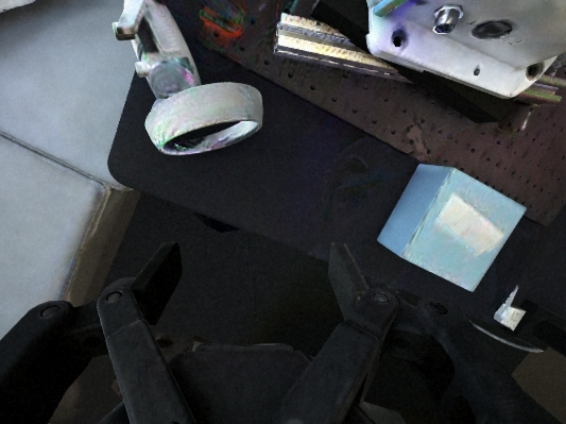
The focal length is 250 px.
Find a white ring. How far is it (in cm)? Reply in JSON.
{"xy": [216, 102], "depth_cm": 17.4}
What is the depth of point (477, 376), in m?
0.066
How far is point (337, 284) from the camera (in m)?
0.124
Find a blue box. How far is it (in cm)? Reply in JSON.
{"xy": [435, 201], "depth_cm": 25.8}
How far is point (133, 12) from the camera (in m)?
0.185
